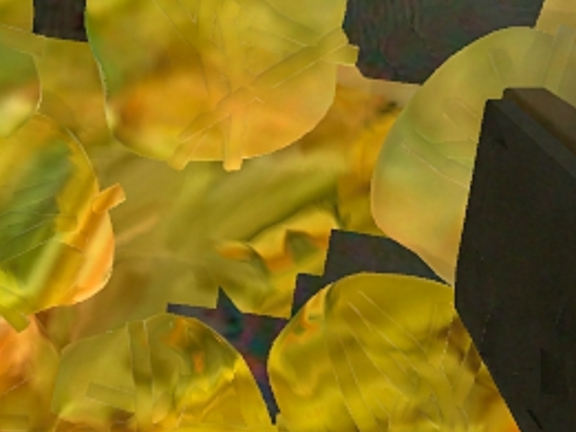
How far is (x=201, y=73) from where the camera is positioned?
140 millimetres

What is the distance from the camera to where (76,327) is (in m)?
0.167

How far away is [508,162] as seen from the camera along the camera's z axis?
7.1 cm

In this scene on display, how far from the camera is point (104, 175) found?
0.160 metres

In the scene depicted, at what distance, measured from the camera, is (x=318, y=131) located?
162 mm

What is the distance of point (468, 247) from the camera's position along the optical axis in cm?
8.2

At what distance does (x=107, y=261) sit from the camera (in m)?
0.150

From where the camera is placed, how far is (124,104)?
0.456ft

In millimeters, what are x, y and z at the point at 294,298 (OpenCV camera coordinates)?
(1, 18, 177)

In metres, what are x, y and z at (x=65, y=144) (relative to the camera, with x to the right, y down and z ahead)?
(-0.043, -0.014, 0.146)

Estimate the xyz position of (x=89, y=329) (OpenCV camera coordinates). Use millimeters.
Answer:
(-44, 25, 168)

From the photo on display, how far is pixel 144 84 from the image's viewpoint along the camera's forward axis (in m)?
0.138
